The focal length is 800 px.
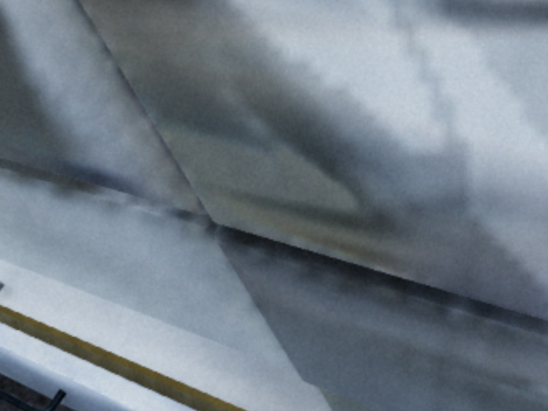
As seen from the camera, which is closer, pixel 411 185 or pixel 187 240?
pixel 411 185

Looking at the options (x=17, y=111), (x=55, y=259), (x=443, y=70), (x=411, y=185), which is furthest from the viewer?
(x=55, y=259)

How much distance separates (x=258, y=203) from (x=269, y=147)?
1.68 inches

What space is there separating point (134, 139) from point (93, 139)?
2.9 centimetres

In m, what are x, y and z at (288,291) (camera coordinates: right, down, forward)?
(0.006, 0.038, 0.351)

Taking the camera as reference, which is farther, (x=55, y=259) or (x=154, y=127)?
(x=55, y=259)

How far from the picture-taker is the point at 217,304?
42.4cm

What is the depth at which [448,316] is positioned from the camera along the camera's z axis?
0.292 meters

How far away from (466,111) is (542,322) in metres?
0.103

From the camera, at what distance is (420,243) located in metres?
0.269

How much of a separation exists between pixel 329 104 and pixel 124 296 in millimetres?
302

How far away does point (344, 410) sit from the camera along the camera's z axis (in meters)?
0.473

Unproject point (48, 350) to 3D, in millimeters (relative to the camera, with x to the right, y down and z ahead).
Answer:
(-201, 130, 714)

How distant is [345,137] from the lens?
24.1cm

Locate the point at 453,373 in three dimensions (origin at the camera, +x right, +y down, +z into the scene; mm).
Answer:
(75, 70, 332)

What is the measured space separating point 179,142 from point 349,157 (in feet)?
0.259

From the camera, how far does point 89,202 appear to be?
0.397 m

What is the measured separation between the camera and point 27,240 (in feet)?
1.673

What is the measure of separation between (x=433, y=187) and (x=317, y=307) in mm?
125

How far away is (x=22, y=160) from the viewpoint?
408 mm

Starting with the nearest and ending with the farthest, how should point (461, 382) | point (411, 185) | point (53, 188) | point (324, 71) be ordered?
point (324, 71), point (411, 185), point (461, 382), point (53, 188)

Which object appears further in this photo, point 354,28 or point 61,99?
point 61,99

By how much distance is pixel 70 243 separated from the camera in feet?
1.539
